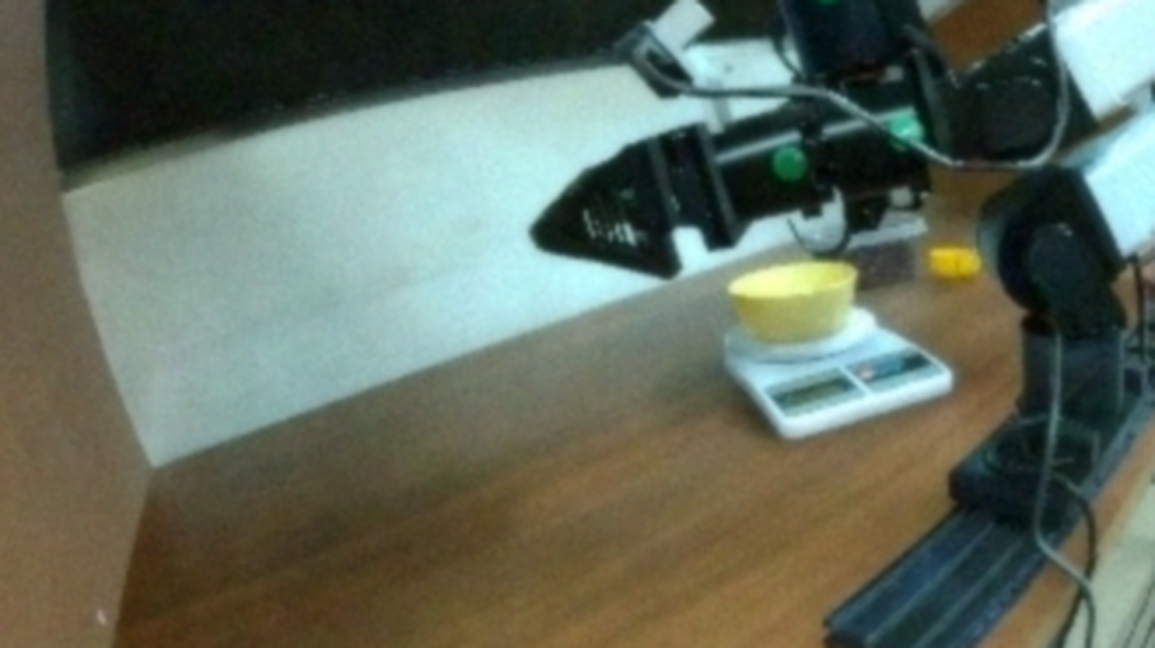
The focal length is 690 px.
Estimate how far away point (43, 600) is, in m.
0.285
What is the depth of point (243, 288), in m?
0.763
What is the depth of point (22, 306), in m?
0.415
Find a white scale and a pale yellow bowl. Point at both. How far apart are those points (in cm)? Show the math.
White scale: at (831, 376), depth ≈ 55.0 cm
Pale yellow bowl: at (810, 316), depth ≈ 57.6 cm
Gap across the image ≈ 5.0 cm
Depth gap = 57.6 − 55.0 = 2.6 cm
Distance = √(gap across the image² + depth gap²) = √(5.0² + 2.6²) = 5.6 cm
